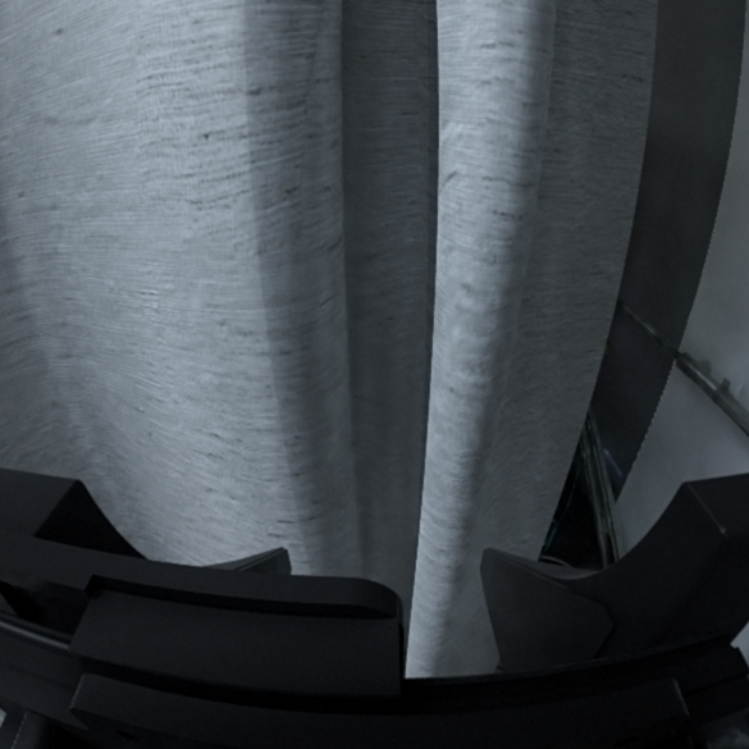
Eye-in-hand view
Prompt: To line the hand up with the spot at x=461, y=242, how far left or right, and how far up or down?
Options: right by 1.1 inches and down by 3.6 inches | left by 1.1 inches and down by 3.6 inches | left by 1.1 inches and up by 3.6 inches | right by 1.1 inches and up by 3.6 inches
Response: right by 1.1 inches and up by 3.6 inches

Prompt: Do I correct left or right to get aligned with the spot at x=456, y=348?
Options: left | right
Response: right

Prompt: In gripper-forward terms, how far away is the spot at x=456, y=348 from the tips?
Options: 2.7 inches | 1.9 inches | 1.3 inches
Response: 2.7 inches

